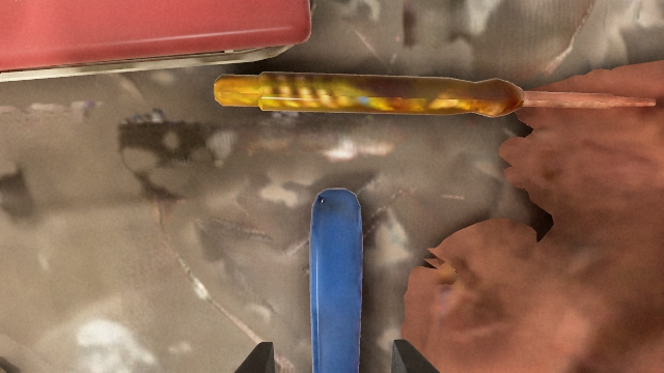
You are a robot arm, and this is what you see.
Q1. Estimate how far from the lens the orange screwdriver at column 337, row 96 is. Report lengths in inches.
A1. That's 5.5 inches.

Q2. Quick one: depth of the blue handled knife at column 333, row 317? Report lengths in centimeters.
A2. I'd say 15.3 centimeters.

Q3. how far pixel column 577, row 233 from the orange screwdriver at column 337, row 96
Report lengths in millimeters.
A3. I'd say 78 millimeters.

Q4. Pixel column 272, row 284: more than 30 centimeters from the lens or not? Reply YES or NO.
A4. NO

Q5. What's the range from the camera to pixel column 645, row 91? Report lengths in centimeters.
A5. Depth: 15.3 centimeters.

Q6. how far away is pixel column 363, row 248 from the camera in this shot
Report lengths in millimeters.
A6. 160 millimeters, roughly.

